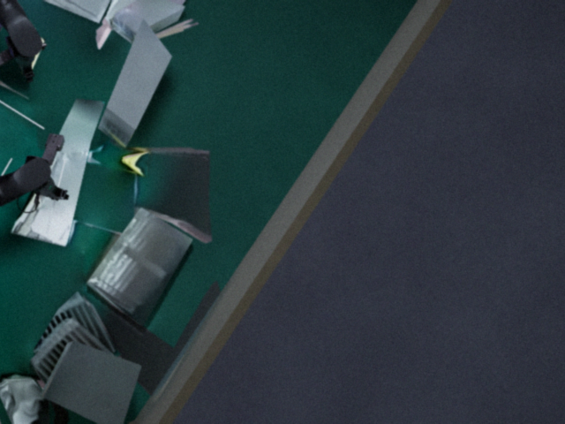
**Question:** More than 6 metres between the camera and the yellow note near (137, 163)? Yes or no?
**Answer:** No.

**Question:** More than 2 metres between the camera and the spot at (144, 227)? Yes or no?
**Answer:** Yes.

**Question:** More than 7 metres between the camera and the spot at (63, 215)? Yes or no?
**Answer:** No.

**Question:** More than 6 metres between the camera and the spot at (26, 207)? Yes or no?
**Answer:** No.

